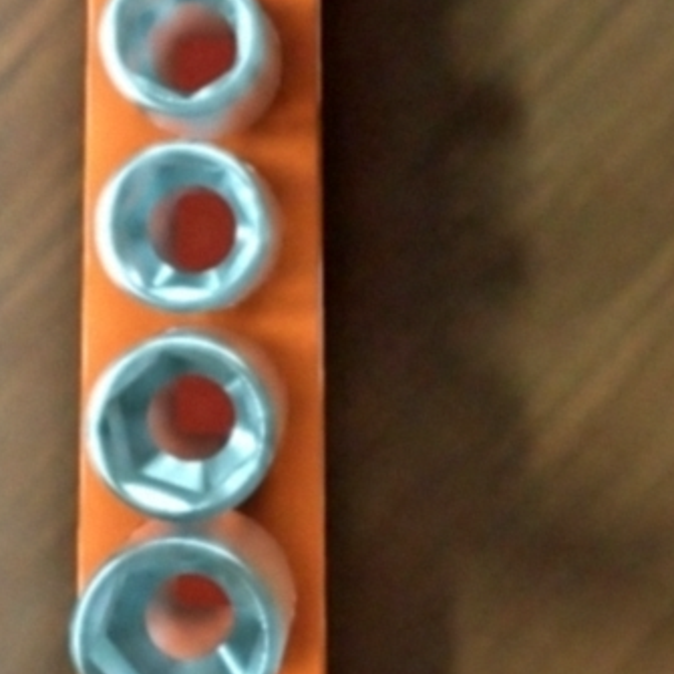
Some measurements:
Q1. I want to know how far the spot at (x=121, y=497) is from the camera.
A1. ~82 millimetres

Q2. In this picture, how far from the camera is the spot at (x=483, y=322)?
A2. ~103 millimetres

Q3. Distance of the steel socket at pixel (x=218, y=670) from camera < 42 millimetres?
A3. no

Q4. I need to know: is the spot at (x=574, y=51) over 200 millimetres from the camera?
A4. no

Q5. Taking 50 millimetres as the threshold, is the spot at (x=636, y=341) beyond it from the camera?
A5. yes

